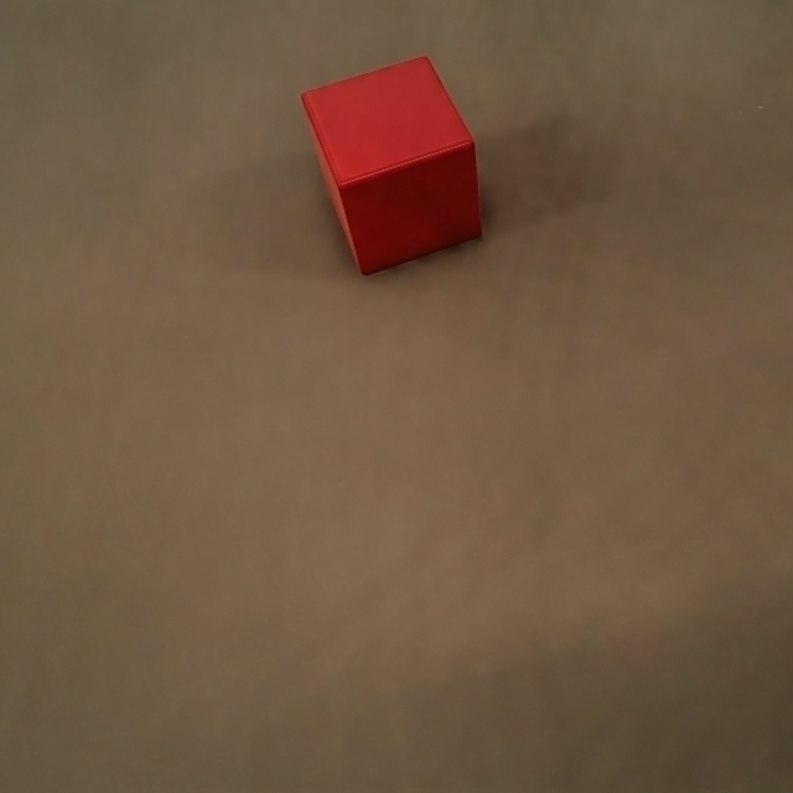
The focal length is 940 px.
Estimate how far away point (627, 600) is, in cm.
28.5
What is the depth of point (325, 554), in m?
0.298
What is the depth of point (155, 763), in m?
0.267
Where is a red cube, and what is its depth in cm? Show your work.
Location: (429, 166)
Edges: (369, 72), (430, 253)
Span in pixels = √((430 - 369)² + (253 - 72)²) = 191 px
Physical span ≈ 6.8 cm
Distance from the camera = focal length × physical span / span in pixels = 940 × 6.8 / 191 = 33.5 cm
